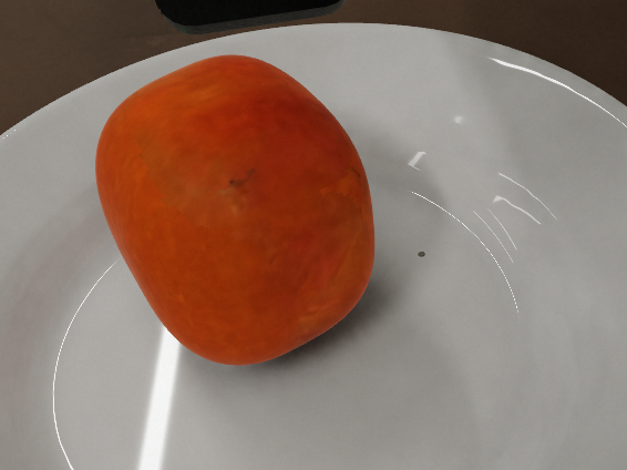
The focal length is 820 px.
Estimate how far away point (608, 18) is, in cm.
31.5
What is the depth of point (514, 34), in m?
0.318
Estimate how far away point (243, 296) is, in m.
0.181
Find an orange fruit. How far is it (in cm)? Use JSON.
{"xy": [221, 173], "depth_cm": 17.2}
